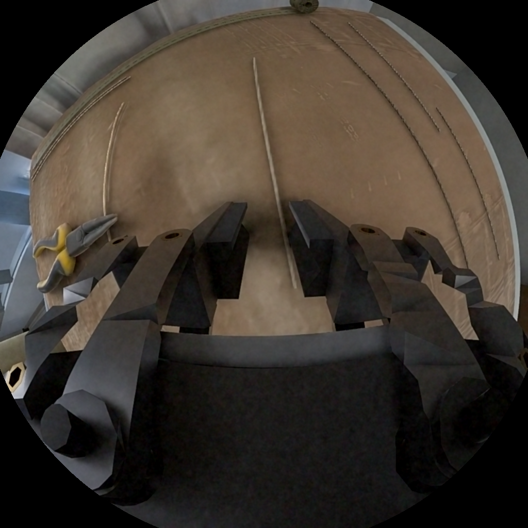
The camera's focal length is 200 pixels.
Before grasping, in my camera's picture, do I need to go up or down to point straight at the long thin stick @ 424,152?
up
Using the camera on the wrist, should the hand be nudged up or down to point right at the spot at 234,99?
up
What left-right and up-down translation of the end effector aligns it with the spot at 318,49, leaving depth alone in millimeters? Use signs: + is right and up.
48, 159
